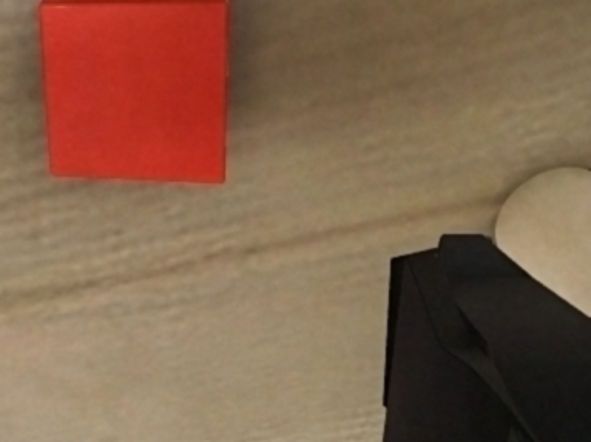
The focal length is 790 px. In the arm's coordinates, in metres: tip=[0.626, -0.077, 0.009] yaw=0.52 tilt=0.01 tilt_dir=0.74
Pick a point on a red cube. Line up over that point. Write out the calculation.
Red cube: at (150, 99)
Going straight down, the gripper lands at: (158, 151)
Gap right in the image ≈ -0.002 m
Gap up in the image ≈ 0.009 m
Image right, in the arm's axes = (cos(yaw), sin(yaw)) = (cos(0.52), sin(0.52)) = (0.868, 0.497)
Image up, in the arm's axes = (-sin(yaw), cos(yaw)) = (-0.497, 0.868)
Move = gap right · image right + gap up · image up = -0.002 · (0.868, 0.497) + 0.009 · (-0.497, 0.868) = (-0.006, 0.007) m
Target = tip + move = (0.626, -0.077) + (-0.006, 0.007) = (0.620, -0.070) m
Length of the move = √((-0.006)² + 0.007²) = 0.009 m
Lined up to begin with (within 0.02 m)? 0.009 < 0.02, so yes
